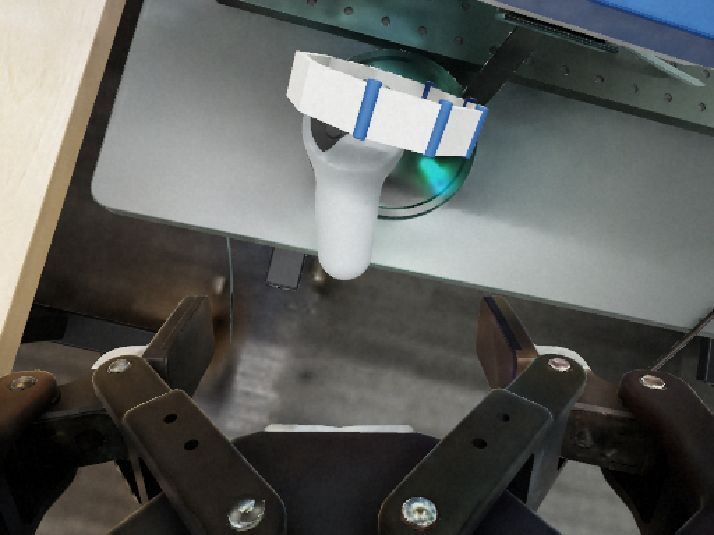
- Compute the up-down displacement of the white angular gadget at pixel column 354, row 134 from the gripper's pointing axis in the end effector's frame.
- 4.9 cm up.
- Compute the up-down displacement of point column 431, row 6 from the gripper's pointing axis in the end effector's frame.
- 10.8 cm up.
- Compute the up-down displacement of point column 282, row 66 from the gripper's pointing axis in the end effector's frame.
- 7.1 cm up.
- Along the approach vector, what's the offset from the TCP to the white angular gadget at pixel column 354, row 134?
- 4.8 cm.
- what's the forward distance to point column 282, row 66 from the fingertips along the gripper's axis
- 20.4 cm.
- Would a move to the left bring the gripper in line with point column 282, row 66?
- Yes.
- Does reaching point column 431, row 6 mean moving the hand left or right?
- Right.
- Moving forward 9 cm along where it's aimed, does the hand stay short of point column 713, row 234?
- Yes.
